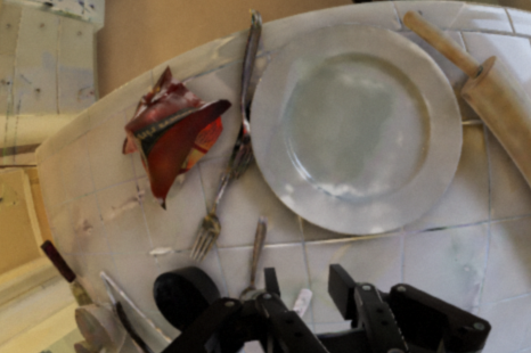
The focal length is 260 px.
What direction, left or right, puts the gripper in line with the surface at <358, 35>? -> Right, I think.
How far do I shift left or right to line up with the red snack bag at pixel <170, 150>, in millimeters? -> 114 mm to the left, approximately.
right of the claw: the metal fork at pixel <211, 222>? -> No.
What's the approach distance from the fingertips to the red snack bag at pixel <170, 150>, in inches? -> It's 3.7 in.
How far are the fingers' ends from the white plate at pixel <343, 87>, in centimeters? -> About 18.7 cm straight-line.
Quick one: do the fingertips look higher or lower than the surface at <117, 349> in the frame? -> The fingertips are higher in the frame.
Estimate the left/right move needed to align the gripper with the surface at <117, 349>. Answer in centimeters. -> 29.4 cm to the left, roughly.
